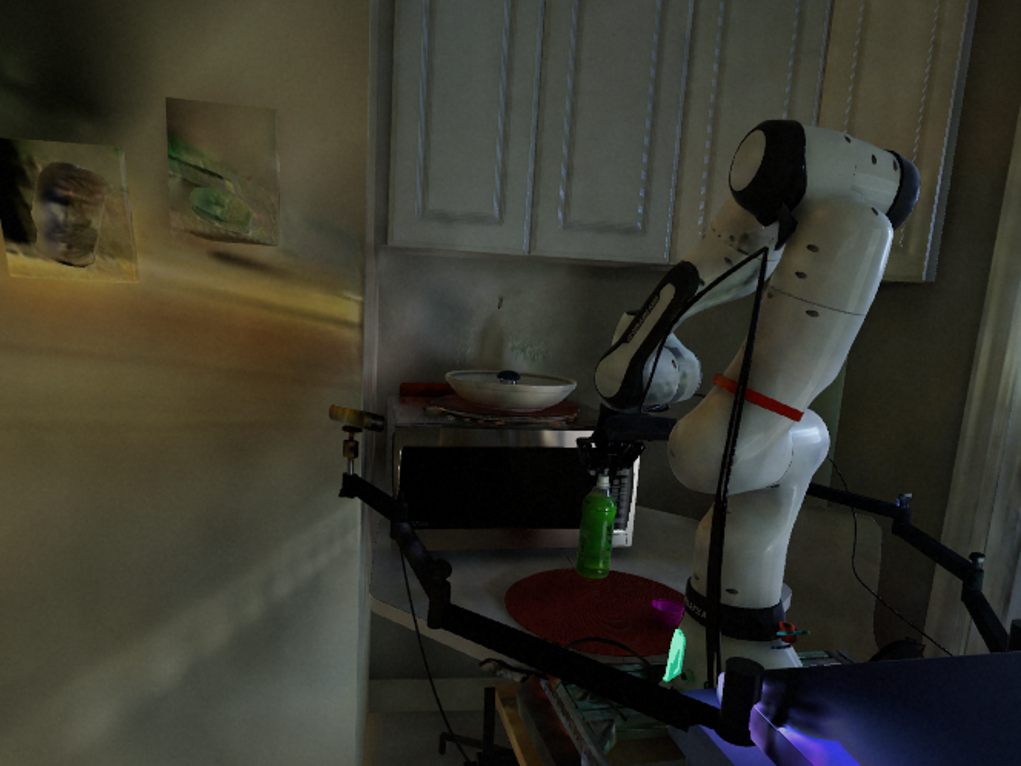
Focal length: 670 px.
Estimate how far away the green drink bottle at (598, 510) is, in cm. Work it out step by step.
Actual span ≈ 20.6 cm
Opposite edges: (591, 578), (602, 473)
Span in the image = √((602 − 591)² + (578 − 473)²) = 106 px
Depth = focal length × actual span / span in the image = 670 × 20.6 / 106 = 130.2 cm
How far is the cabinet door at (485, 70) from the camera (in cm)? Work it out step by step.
Actual span ≈ 32.6 cm
Opposite edges: (393, 65), (539, 74)
Span in the image = √((539 − 393)² + (74 − 65)²) = 146 px
Depth = focal length × actual span / span in the image = 670 × 32.6 / 146 = 149.6 cm
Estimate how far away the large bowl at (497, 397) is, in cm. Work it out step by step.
Actual span ≈ 27.7 cm
Opposite edges: (453, 388), (568, 394)
Span in the image = √((568 − 453)² + (394 − 388)²) = 115 px
Depth = focal length × actual span / span in the image = 670 × 27.7 / 115 = 161.4 cm
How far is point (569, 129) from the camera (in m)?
1.534
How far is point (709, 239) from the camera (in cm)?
93.0
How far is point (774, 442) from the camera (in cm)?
75.8
